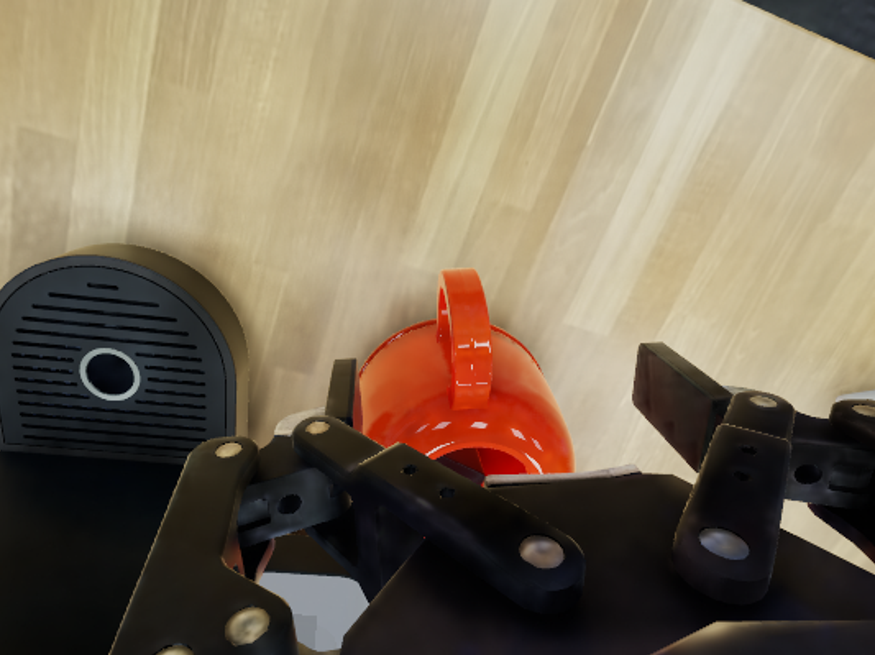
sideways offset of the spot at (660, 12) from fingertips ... Right 9.0 centimeters
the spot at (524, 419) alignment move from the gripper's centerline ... Right 2.1 centimeters, down 3.6 centimeters
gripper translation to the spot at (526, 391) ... Right 2.5 centimeters, down 3.0 centimeters, forward 3.6 centimeters
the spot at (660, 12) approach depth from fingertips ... 10.3 centimeters
